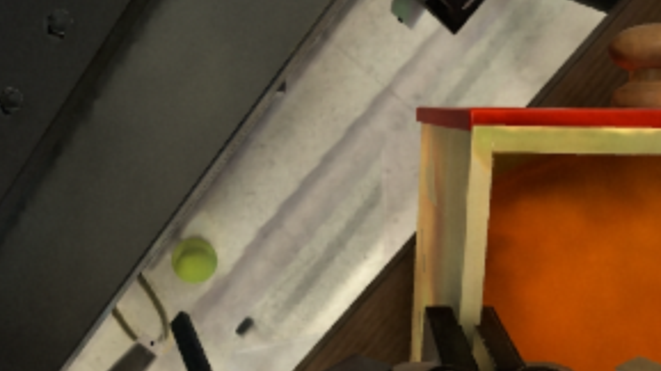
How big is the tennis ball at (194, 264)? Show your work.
Real size ≈ 6.4 cm
Edge pixels: (194, 238), (194, 283)
Apparent size = 283 − 238 = 45 px
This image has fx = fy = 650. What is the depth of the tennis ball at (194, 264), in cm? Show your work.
Distance from the camera = focal length × real size ÷ apparent size = 650 × 6.4 ÷ 45 = 92.4 cm
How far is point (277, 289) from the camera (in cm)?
97.6
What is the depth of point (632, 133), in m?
0.144
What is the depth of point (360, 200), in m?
0.940
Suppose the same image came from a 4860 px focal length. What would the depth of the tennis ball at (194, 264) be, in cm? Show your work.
Distance from the camera = focal length × real size ÷ apparent size = 4860 × 6.4 ÷ 45 = 691.2 cm
